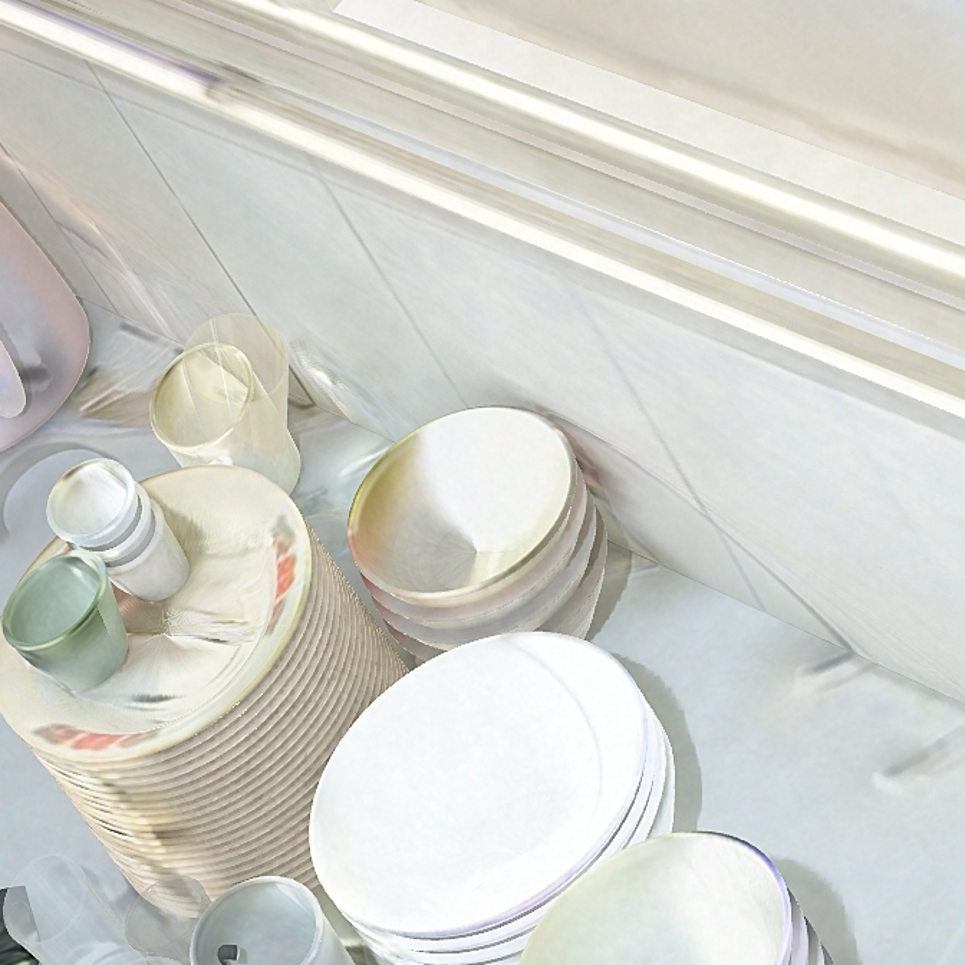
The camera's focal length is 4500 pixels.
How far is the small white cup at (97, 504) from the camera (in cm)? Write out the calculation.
True size ≈ 5.3 cm
Opposite edges: (51, 528), (134, 486)
Size in the image = √((134 - 51)² + (528 - 486)²) = 93 px
Distance from the camera = focal length · true size / size in the image = 4500 · 5.3 / 93 = 256.5 cm
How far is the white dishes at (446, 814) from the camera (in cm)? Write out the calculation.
True size ≈ 20.2 cm
Opposite edges: (340, 908), (620, 663)
Size in the image = √((620 - 340)² + (908 - 663)²) = 372 px
Distance from the camera = focal length · true size / size in the image = 4500 · 20.2 / 372 = 244.4 cm
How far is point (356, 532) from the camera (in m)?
2.568
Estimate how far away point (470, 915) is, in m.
2.465
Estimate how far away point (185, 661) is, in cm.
250.7
